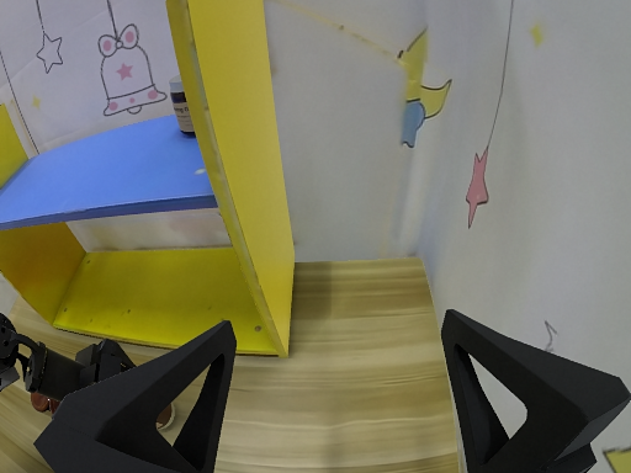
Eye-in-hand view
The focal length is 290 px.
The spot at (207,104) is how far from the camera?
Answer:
about 14.4 centimeters
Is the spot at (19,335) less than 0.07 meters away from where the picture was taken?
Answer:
no
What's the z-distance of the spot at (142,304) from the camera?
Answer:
about 43.8 centimeters
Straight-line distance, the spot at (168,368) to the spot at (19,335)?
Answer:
about 27.5 centimeters
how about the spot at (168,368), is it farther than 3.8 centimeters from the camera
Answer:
yes
